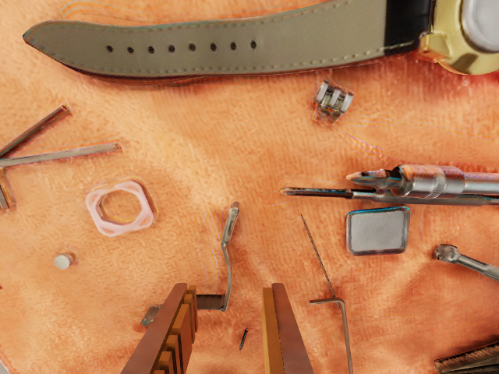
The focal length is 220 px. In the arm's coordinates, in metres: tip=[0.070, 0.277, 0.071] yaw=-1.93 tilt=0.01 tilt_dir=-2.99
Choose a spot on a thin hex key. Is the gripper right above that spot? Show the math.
Thin hex key: at (344, 320)
Where the gripper would land: (234, 268)
Error right in the image ≈ 0.048 m
Error up in the image ≈ -0.024 m
Image right, in the arm's axes = (cos(yaw), sin(yaw)) = (cos(-1.93), sin(-1.93)) = (-0.352, -0.936)
Image up, in the arm's axes = (-sin(yaw), cos(yaw)) = (0.936, -0.352)
Move = error right × image right + error up × image up = 0.048 × (-0.352, -0.936) + (-0.024) × (0.936, -0.352) = (-0.039, -0.036) m
Goal = tip + move = (0.070, 0.277) + (-0.039, -0.036) = (0.031, 0.241) m
Length of the move = √((-0.039)² + (-0.036)²) = 0.053 m
Lined up (within 0.02 m)? 0.053 ≥ 0.02, so no
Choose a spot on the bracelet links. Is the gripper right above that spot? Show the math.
Bracelet links: at (330, 100)
Where the gripper would land: (234, 268)
Error right in the image ≈ 0.035 m
Error up in the image ≈ 0.066 m
Image right, in the arm's axes = (cos(yaw), sin(yaw)) = (cos(-1.93), sin(-1.93)) = (-0.352, -0.936)
Image up, in the arm's axes = (-sin(yaw), cos(yaw)) = (0.936, -0.352)
Move = error right × image right + error up × image up = 0.035 × (-0.352, -0.936) + 0.066 × (0.936, -0.352) = (0.049, -0.056) m
Goal = tip + move = (0.070, 0.277) + (0.049, -0.056) = (0.119, 0.221) m
Length of the move = √(0.049² + (-0.056)²) = 0.074 m
Lined up (within 0.02 m)? 0.074 ≥ 0.02, so no
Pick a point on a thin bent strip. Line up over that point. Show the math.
Thin bent strip: at (235, 210)
Where the gripper would land: (234, 268)
Error right in the image ≈ 0.002 m
Error up in the image ≈ 0.029 m
Image right, in the arm's axes = (cos(yaw), sin(yaw)) = (cos(-1.93), sin(-1.93)) = (-0.352, -0.936)
Image up, in the arm's axes = (-sin(yaw), cos(yaw)) = (0.936, -0.352)
Move = error right × image right + error up × image up = 0.002 × (-0.352, -0.936) + 0.029 × (0.936, -0.352) = (0.026, -0.012) m
Goal = tip + move = (0.070, 0.277) + (0.026, -0.012) = (0.096, 0.265) m
Length of the move = √(0.026² + (-0.012)²) = 0.029 m
Lined up already (within 0.02 m)? 0.029 ≥ 0.02, so no
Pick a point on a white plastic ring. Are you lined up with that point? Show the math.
White plastic ring: at (133, 185)
Where the gripper would land: (234, 268)
Error right in the image ≈ -0.036 m
Error up in the image ≈ 0.037 m
Image right, in the arm's axes = (cos(yaw), sin(yaw)) = (cos(-1.93), sin(-1.93)) = (-0.352, -0.936)
Image up, in the arm's axes = (-sin(yaw), cos(yaw)) = (0.936, -0.352)
Move = error right × image right + error up × image up = -0.036 × (-0.352, -0.936) + 0.037 × (0.936, -0.352) = (0.047, 0.021) m
Goal = tip + move = (0.070, 0.277) + (0.047, 0.021) = (0.117, 0.298) m
Length of the move = √(0.047² + 0.021²) = 0.051 m
Lined up (within 0.02 m)? 0.051 ≥ 0.02, so no
